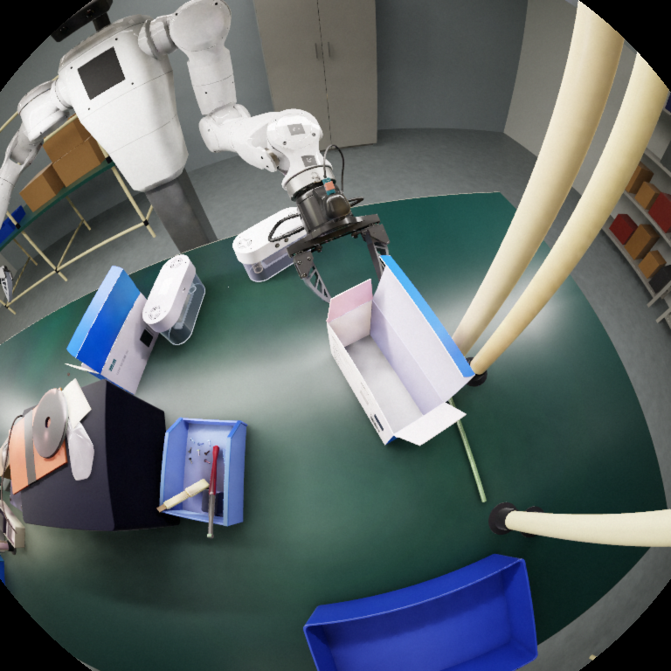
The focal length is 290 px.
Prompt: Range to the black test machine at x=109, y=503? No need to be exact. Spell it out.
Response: twenty-two centimetres

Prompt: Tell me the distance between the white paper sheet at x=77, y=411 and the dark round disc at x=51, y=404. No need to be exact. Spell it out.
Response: seven centimetres

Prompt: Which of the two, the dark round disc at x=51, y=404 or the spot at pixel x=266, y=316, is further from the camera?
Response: the spot at pixel x=266, y=316

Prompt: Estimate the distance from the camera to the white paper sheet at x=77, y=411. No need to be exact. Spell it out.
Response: twenty-seven centimetres

